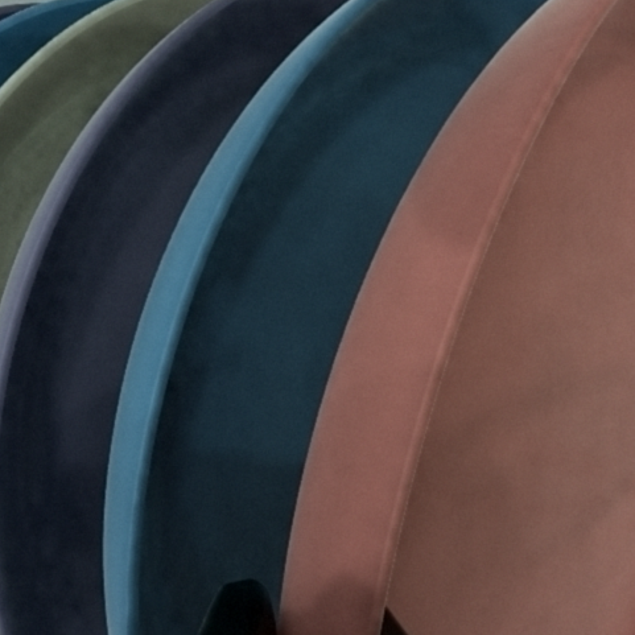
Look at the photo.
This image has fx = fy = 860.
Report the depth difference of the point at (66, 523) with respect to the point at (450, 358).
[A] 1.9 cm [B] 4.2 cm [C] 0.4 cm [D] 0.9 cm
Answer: B
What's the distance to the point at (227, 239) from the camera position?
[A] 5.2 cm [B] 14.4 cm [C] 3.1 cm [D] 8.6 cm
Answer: B
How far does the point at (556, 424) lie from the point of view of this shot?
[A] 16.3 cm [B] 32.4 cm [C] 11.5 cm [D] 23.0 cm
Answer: A
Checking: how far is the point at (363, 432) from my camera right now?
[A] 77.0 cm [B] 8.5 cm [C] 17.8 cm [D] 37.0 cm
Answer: B
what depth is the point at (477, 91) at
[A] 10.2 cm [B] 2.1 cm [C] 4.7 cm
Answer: A
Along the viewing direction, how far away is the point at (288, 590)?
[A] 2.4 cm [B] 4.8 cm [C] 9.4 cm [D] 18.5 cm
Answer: C
